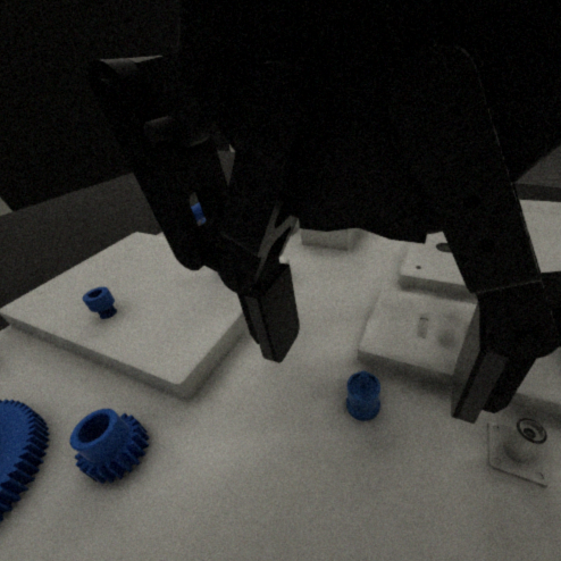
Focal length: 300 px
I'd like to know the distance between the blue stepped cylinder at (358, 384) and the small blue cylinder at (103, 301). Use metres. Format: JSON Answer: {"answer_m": 0.141}
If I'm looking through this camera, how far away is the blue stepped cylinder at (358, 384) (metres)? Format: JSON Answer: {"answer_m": 0.117}
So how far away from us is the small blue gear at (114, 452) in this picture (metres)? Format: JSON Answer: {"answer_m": 0.116}
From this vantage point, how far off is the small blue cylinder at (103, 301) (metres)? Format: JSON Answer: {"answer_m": 0.172}
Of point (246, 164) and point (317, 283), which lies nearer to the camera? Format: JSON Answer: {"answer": "point (246, 164)"}
